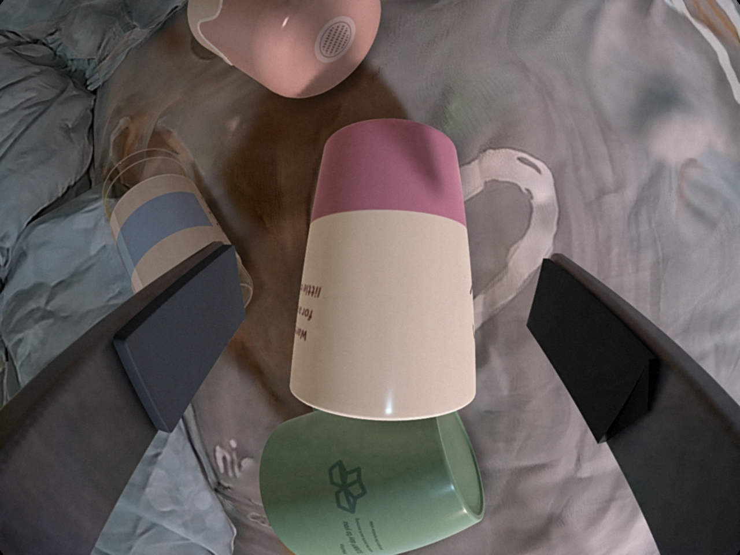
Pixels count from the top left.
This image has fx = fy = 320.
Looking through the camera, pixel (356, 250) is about 4.1 inches away.
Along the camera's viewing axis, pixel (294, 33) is 4.3 inches out.
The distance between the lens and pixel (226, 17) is 4.2 inches.
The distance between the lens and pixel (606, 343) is 1.8 inches.
